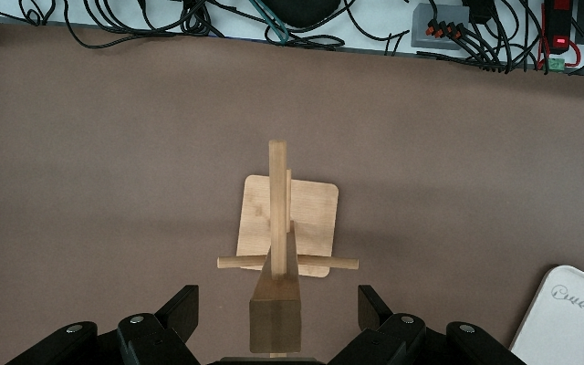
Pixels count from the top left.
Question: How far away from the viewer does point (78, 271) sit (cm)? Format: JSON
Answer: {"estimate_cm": 47.0}

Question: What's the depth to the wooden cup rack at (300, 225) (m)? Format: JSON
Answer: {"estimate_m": 0.460}

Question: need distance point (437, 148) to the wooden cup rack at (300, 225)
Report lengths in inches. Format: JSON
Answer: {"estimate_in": 11.0}

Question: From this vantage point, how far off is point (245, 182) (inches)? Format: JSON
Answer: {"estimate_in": 18.1}

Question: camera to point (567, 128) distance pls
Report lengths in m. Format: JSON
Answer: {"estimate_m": 0.477}

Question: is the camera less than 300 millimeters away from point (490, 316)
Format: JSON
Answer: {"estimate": false}

